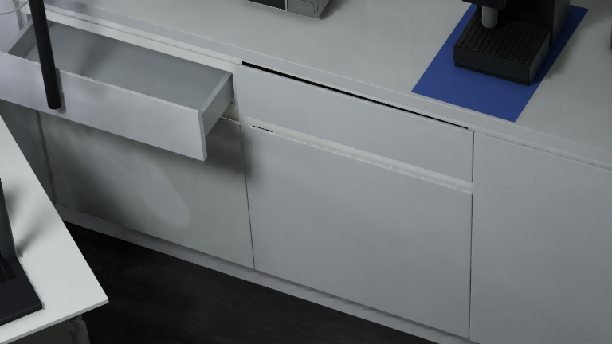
[INFO] sensor-to-point at (234, 217) distance: 15.7 ft.
[INFO] depth to the drawer @ (406, 129): 14.0 ft.
[INFO] the point at (133, 153) distance from lens: 15.7 ft.
[INFO] the cabinet door @ (417, 269) range from camera: 15.1 ft.
[INFO] distance from the cabinet door @ (417, 269) to the mat @ (449, 80): 1.9 ft.
